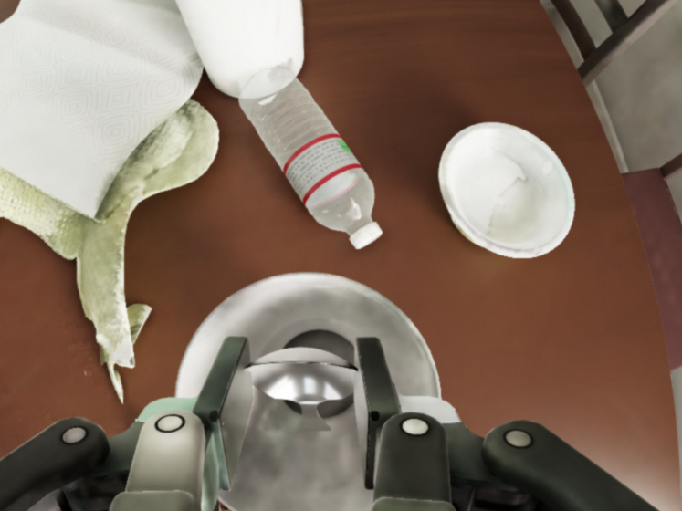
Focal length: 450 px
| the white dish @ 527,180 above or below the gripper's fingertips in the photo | above |
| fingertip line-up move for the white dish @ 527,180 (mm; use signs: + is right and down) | 208, -25 |
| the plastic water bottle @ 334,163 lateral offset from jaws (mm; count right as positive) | 13 |
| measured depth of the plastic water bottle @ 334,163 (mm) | 375 |
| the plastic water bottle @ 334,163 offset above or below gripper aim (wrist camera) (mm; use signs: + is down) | -35 |
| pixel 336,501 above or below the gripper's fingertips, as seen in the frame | below |
